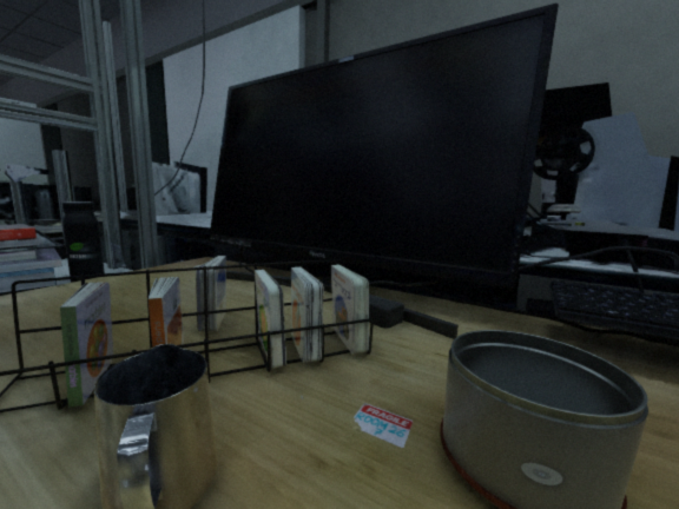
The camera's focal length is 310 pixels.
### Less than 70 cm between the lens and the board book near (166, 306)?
yes

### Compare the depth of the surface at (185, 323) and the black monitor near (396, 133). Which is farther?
the black monitor near (396, 133)

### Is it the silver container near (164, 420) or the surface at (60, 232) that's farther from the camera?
the surface at (60, 232)

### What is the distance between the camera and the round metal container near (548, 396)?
28.9 cm

